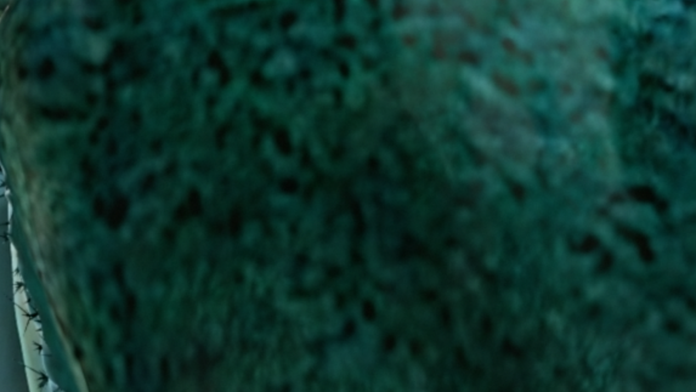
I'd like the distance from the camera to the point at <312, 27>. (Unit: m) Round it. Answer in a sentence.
The distance from the camera to the point at <312, 27> is 0.08 metres.

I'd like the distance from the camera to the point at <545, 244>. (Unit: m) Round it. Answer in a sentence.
The distance from the camera to the point at <545, 244> is 0.09 metres.

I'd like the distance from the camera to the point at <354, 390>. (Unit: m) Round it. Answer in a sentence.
The distance from the camera to the point at <354, 390> is 0.08 metres.

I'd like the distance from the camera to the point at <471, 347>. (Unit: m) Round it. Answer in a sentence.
The distance from the camera to the point at <471, 347> is 0.08 metres.

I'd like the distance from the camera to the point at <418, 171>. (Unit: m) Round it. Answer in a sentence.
The distance from the camera to the point at <418, 171> is 0.08 metres.

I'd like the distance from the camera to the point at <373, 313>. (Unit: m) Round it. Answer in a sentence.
The distance from the camera to the point at <373, 313> is 0.08 metres.

